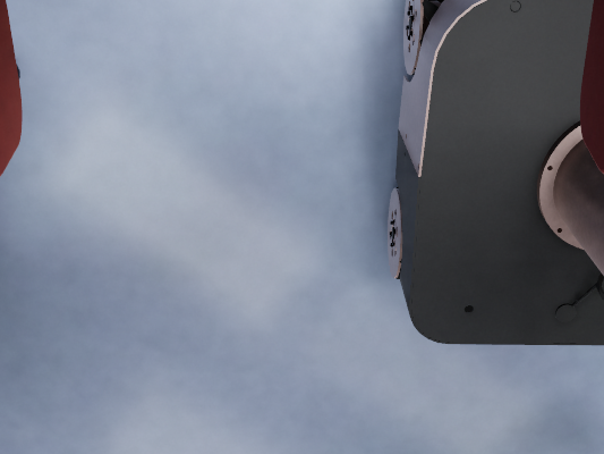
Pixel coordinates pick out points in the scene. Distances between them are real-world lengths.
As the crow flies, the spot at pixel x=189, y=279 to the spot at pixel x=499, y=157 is 0.58 metres.
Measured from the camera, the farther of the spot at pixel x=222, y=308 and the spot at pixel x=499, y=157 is the spot at pixel x=222, y=308.
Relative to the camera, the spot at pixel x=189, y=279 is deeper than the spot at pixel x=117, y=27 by 0.18 metres.
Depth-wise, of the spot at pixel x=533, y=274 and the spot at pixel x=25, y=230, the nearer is the spot at pixel x=533, y=274.
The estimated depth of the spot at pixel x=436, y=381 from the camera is 1.44 metres.
